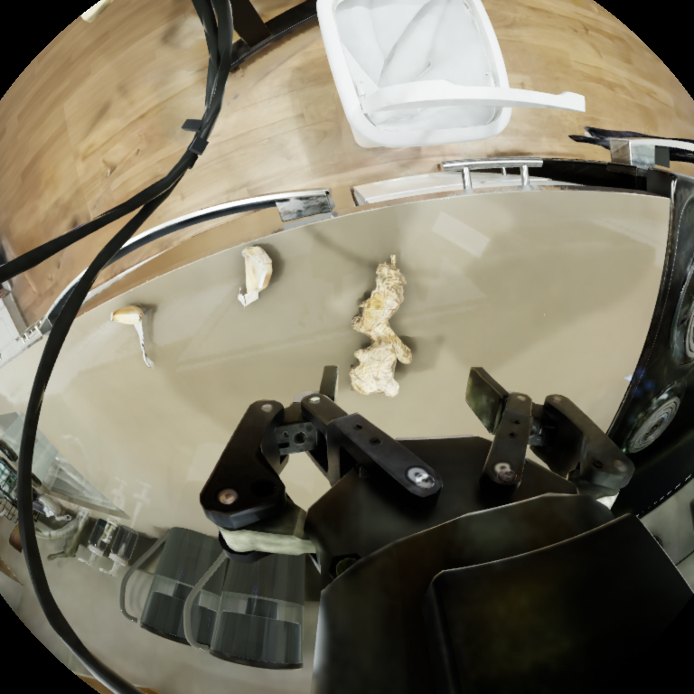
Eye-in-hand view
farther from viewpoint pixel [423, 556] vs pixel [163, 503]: pixel [163, 503]
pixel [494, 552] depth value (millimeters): 30
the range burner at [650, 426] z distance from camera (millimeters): 302
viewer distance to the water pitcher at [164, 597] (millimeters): 329
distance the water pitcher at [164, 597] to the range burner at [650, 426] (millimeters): 938
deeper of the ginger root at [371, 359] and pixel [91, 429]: pixel [91, 429]
